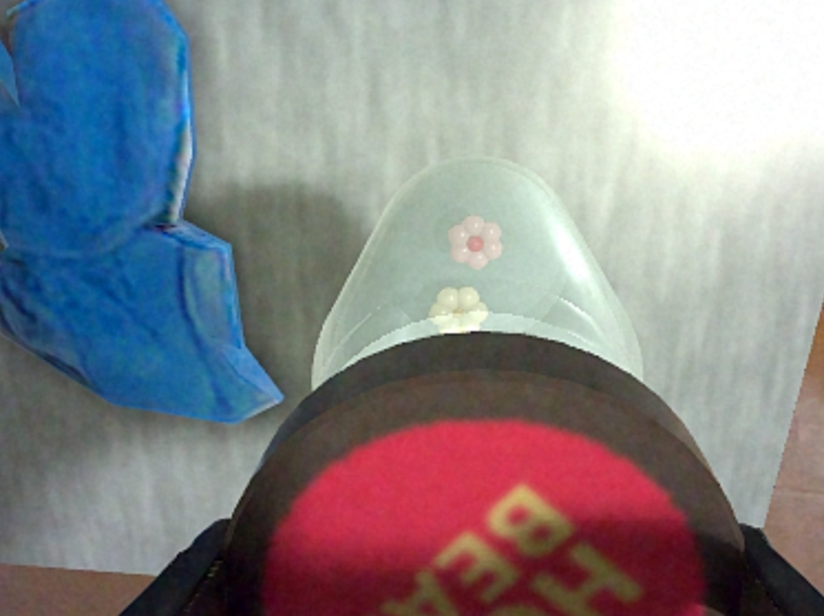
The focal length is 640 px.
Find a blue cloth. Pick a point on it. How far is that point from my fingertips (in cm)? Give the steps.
Where the fingertips would meet: at (482, 551), depth: about 9.4 cm
Blue cloth: at (100, 204), depth: about 21.3 cm
Ahead = object depth - fingertip depth = 21.3 - 9.4 = 11.9 cm
Right of the fingertips: about -12.6 cm
Down from the fingertips: about -5.5 cm
Distance = sqrt(ahead^2 + right^2 + down^2) = sqrt(11.9^2 + (-12.6)^2 + (-5.5)^2) = 18.2 cm
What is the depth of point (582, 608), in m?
0.085
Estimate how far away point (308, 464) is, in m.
0.079
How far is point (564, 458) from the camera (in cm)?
7.9
